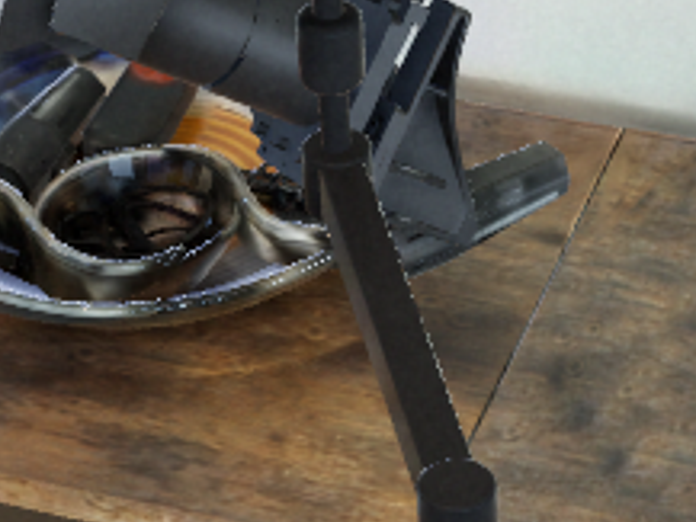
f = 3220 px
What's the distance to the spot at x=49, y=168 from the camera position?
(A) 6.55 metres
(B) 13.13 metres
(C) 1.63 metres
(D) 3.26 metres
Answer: (C)
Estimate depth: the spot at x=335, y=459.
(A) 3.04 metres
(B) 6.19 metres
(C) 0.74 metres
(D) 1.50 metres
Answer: (D)
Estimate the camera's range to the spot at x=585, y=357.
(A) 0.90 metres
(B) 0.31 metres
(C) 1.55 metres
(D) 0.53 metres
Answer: (C)
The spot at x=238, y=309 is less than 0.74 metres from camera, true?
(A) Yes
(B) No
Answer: (B)
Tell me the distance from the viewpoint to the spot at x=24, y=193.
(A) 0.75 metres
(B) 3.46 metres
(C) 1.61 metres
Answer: (C)
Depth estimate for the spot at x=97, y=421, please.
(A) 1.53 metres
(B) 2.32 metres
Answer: (A)
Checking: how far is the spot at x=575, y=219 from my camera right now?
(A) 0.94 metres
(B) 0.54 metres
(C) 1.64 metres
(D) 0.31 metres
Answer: (C)
